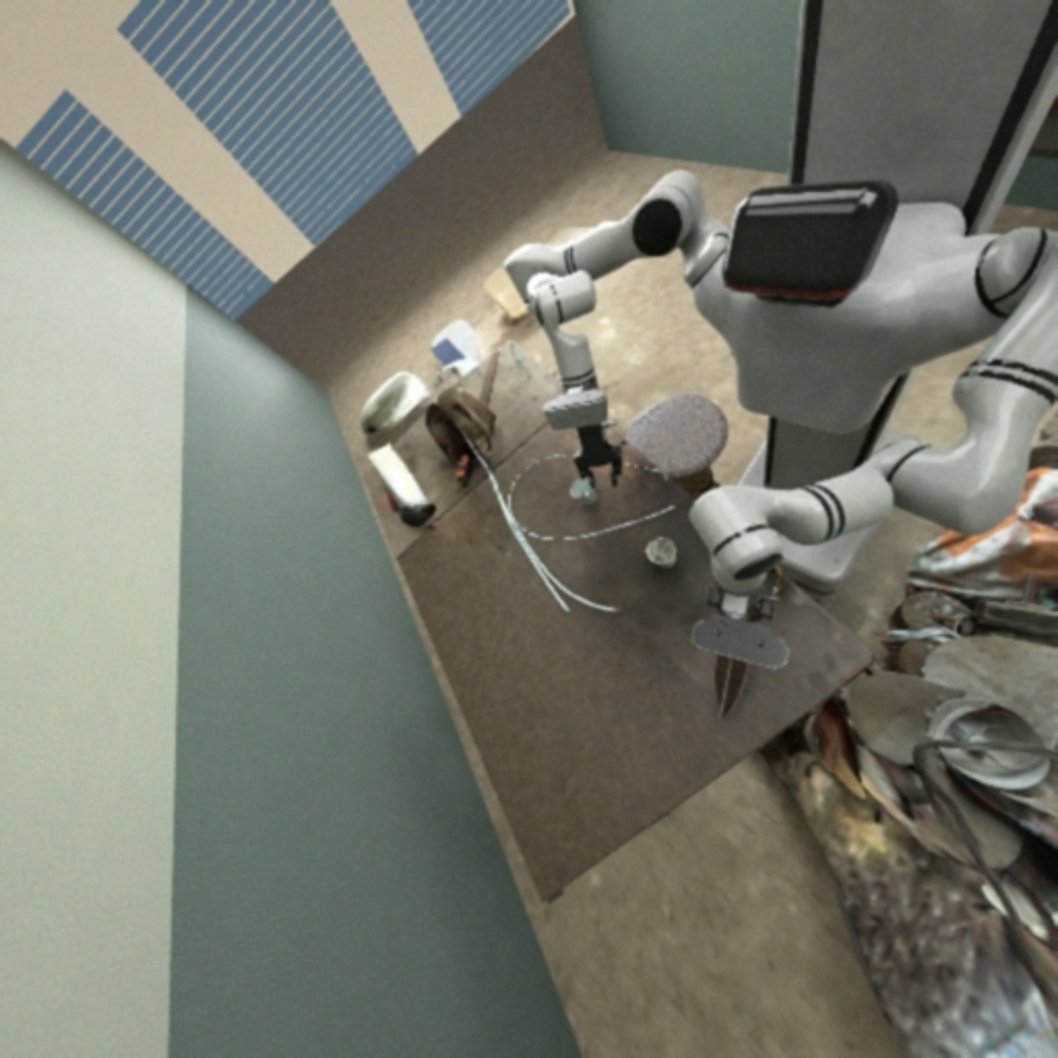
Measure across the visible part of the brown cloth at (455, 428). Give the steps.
Real size: about 18.0 cm
Edge pixels: (436, 441), (488, 407)
Apparent size = sqrt((488 - 436)^2 + (441 - 407)^2) = 62 px
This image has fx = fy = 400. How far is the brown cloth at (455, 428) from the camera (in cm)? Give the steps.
Distance = focal length * real size / apparent size = 400 * 18.0 / 62 = 116.1 cm
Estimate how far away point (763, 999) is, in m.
1.03
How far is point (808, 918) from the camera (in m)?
1.05
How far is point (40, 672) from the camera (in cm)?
75.5
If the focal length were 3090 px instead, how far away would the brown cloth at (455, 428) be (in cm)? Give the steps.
Distance = focal length * real size / apparent size = 3090 * 18.0 / 62 = 897.1 cm
